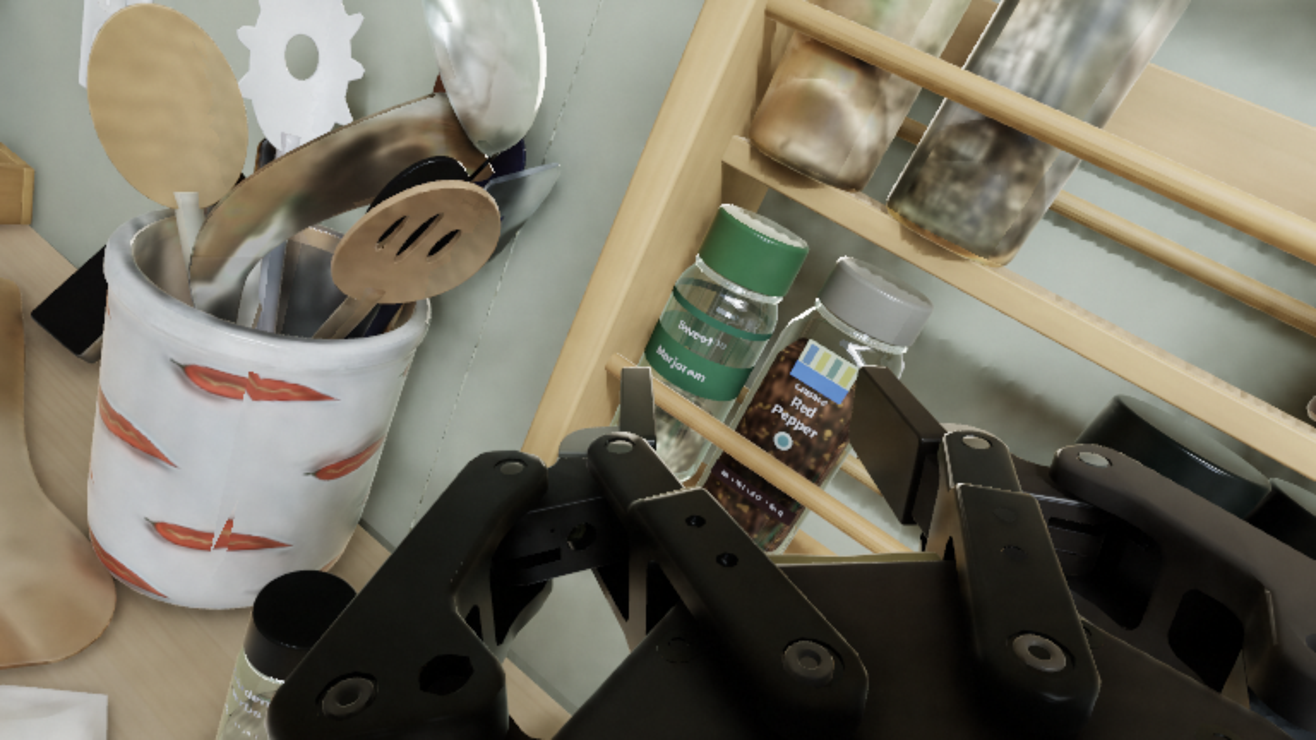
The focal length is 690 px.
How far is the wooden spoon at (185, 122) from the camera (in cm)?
28.2
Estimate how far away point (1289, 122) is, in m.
0.217
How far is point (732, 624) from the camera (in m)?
0.078
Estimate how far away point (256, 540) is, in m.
0.345
